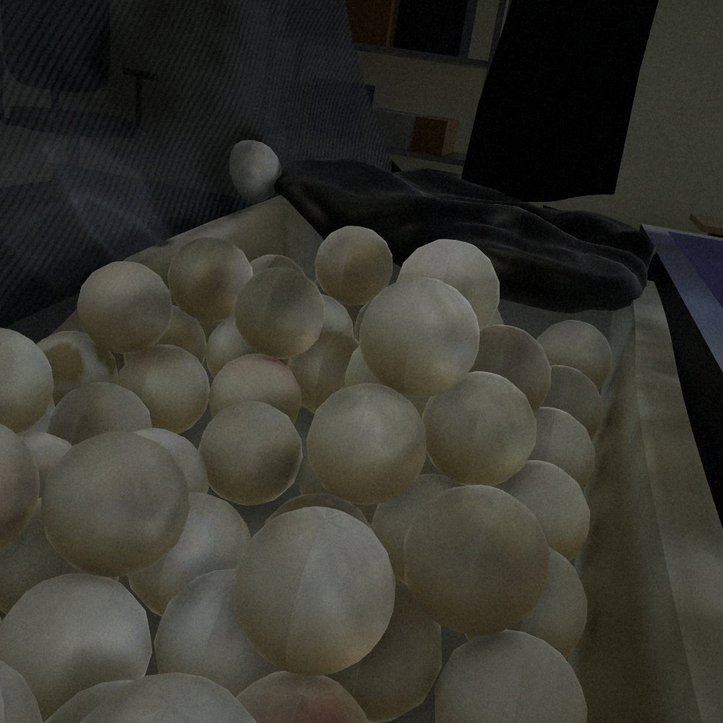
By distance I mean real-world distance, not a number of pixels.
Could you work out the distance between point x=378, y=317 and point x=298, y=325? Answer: ~3.2 in
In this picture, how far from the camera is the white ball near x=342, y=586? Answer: Close to 6.8 in.
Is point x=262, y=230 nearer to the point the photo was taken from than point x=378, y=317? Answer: No
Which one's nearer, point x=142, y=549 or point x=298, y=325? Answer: Going with point x=142, y=549.
